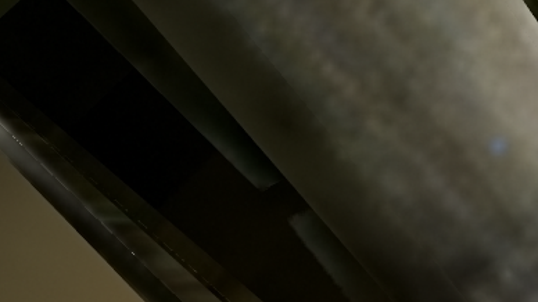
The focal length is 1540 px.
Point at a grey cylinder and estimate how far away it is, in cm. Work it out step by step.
Location: (437, 72)
Endpoints: (306, 202), (529, 9)
Size in pixels = √((529 − 306)² + (202 − 9)²) = 295 px
Actual size ≈ 12.5 cm
Distance from the camera = focal length × actual size ÷ size in pixels = 1540 × 12.5 ÷ 295 = 65.3 cm
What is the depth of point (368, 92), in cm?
60.8
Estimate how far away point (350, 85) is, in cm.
60.5
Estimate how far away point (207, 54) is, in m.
0.610
